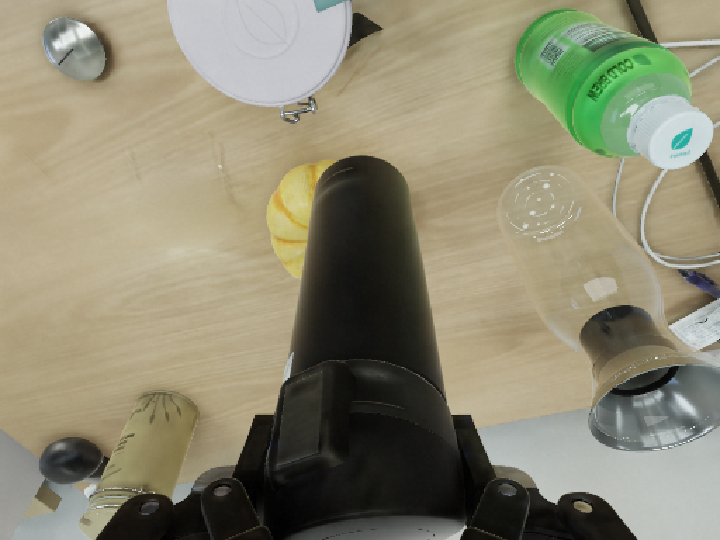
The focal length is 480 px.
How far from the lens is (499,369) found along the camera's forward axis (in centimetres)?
62.9

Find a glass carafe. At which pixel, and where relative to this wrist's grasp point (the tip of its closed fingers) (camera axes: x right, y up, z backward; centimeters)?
(615, 296), offset (16.6, 4.3, -12.9)

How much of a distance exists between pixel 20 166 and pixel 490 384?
23.35 inches

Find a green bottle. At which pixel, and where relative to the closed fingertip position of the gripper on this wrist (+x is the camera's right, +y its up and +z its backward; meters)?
(574, 66), offset (0.129, 0.184, -0.106)

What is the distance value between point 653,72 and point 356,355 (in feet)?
0.732

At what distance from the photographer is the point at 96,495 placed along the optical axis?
549mm

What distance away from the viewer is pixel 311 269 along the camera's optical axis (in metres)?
0.223

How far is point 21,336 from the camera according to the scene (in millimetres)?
605

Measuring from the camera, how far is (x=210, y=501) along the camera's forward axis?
13.0 cm

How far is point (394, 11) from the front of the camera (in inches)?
15.35

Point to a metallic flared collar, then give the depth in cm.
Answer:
[632, 388], 32.0 cm

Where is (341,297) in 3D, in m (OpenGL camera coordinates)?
(-0.008, -0.011, -0.191)

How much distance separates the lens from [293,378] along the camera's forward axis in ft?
0.523

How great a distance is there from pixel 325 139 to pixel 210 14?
0.217 metres

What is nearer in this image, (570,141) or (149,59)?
(149,59)

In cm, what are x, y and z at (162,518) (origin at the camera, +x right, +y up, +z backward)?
(-5.1, -6.4, -12.5)

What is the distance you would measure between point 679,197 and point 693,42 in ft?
0.497

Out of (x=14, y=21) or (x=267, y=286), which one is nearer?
(x=14, y=21)

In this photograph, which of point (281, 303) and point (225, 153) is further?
point (281, 303)

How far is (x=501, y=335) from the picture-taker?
0.594 metres

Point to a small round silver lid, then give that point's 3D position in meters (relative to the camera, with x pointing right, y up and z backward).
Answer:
[78,56], at (-0.233, 0.176, -0.398)
